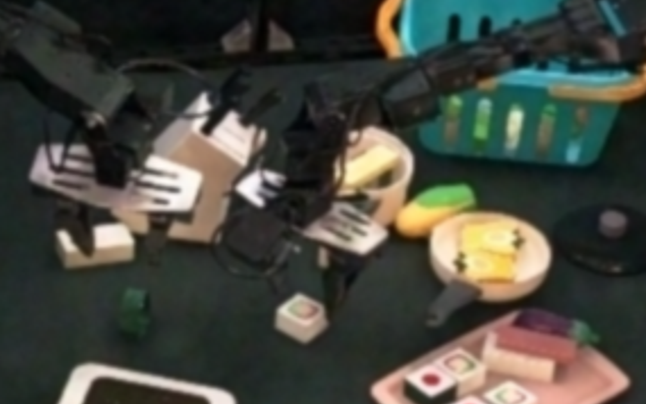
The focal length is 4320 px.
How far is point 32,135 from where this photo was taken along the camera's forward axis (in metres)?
4.343

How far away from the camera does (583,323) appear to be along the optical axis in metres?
4.109

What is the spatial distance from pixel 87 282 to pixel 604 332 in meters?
0.499

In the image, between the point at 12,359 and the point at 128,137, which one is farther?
the point at 12,359

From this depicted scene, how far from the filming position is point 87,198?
3872 millimetres

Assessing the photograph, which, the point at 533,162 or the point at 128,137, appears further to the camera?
the point at 533,162

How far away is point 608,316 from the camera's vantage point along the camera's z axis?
164.58 inches

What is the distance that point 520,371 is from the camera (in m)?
4.082

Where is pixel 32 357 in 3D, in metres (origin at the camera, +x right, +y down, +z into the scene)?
(-0.272, 0.145, 4.050)

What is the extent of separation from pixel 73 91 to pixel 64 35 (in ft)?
0.175

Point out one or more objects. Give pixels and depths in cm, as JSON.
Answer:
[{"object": "lid", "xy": [590, 228], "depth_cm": 427.1}, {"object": "white sushi slice", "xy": [456, 359], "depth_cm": 406.2}]

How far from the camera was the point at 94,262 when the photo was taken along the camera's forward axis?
13.690ft

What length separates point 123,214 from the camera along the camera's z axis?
13.798ft

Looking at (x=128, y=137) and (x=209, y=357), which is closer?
(x=128, y=137)

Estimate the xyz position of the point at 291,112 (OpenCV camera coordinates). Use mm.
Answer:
(-32, -91, 4415)

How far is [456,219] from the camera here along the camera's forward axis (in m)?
4.236

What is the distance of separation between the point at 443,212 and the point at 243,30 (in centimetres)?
34.8

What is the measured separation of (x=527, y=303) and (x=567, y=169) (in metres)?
0.236
